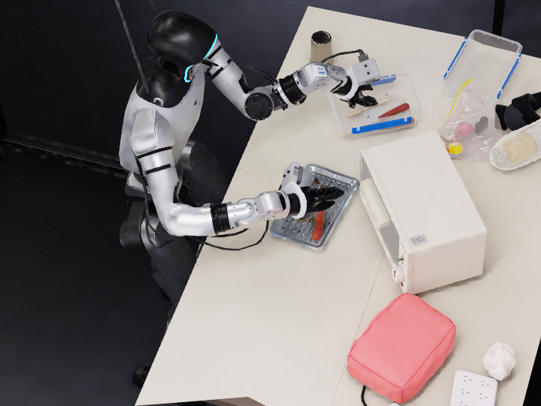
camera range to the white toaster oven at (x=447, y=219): 3.37 m
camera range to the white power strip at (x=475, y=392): 3.29 m
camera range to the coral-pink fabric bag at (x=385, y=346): 3.31 m
